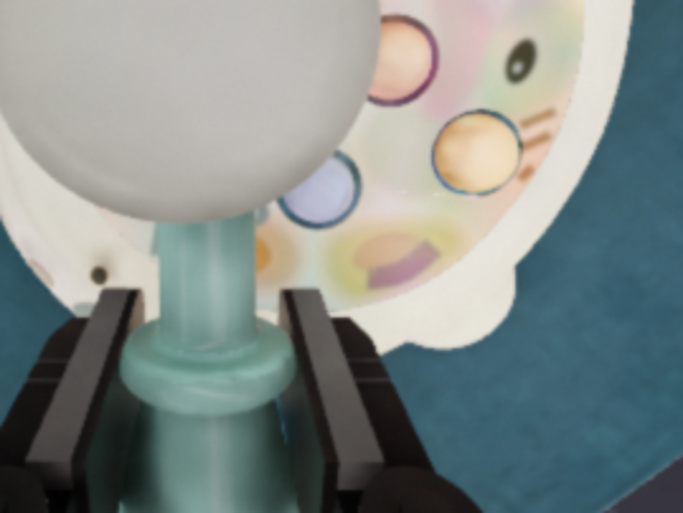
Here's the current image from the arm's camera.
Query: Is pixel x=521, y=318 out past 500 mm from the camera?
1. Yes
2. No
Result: 2. No
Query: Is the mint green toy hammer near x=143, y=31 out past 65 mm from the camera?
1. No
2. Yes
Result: 1. No
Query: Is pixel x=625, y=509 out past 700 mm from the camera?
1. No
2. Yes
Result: 1. No
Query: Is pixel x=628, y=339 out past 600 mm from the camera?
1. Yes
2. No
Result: 2. No
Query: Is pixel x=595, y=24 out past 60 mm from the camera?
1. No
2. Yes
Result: 2. Yes
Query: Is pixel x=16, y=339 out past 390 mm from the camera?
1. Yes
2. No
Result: 2. No
